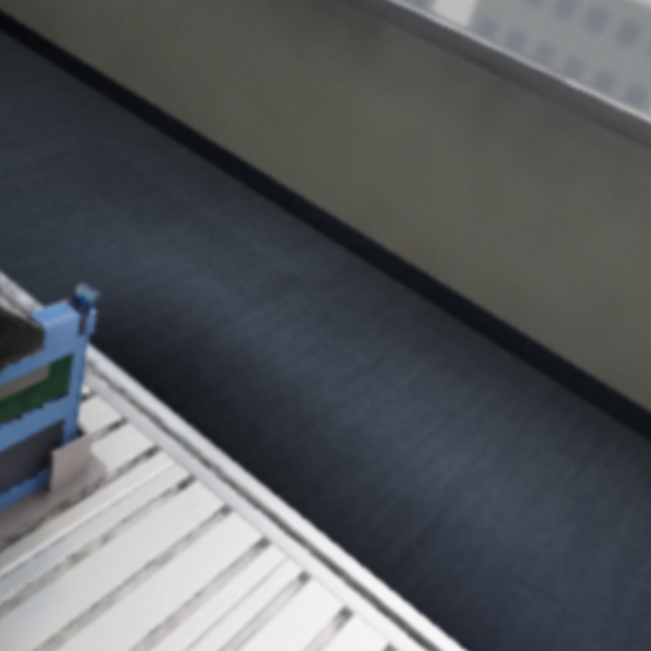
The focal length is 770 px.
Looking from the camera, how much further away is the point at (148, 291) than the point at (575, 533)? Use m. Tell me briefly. Just about 0.30 meters.
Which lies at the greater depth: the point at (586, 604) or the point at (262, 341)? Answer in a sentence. The point at (262, 341) is more distant.
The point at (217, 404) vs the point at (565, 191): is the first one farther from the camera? no
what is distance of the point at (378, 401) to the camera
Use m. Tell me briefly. Around 2.08 meters.
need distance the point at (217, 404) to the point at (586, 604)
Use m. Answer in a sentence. That's roughly 0.97 meters.
